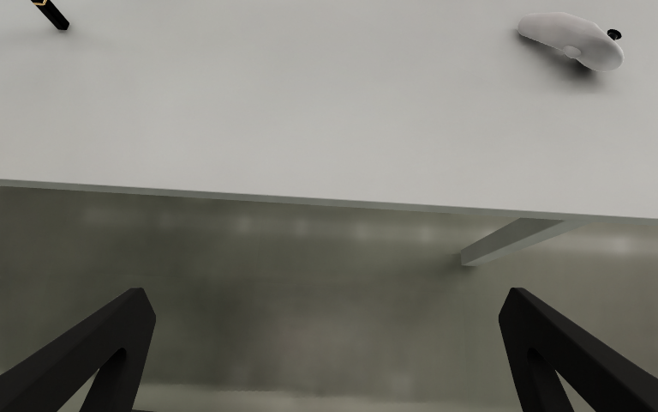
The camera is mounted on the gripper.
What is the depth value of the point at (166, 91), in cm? 44.6 cm
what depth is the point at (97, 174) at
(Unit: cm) 41.0 cm
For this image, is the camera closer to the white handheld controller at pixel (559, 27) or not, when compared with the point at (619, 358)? no
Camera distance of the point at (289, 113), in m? 0.436 m
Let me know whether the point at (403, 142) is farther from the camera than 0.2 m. yes
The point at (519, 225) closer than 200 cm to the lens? yes
